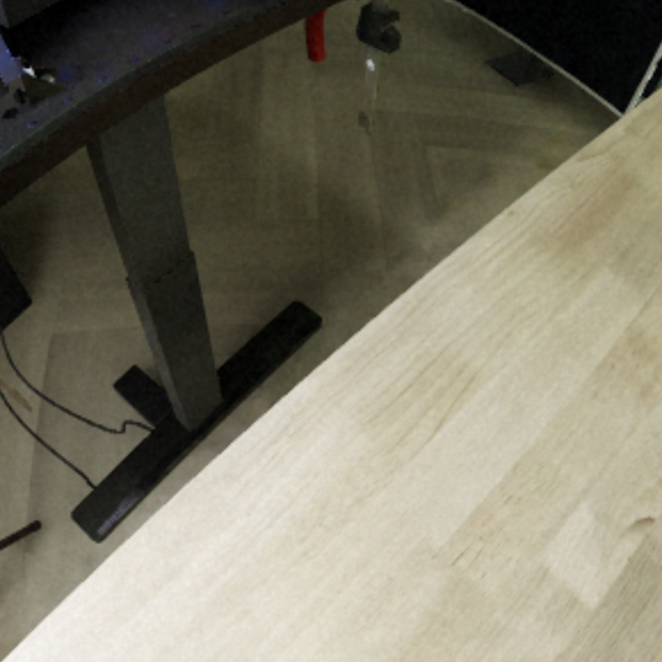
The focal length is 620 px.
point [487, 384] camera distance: 41.1cm
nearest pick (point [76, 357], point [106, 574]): point [106, 574]
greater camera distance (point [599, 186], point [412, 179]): point [412, 179]
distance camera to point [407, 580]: 33.7cm
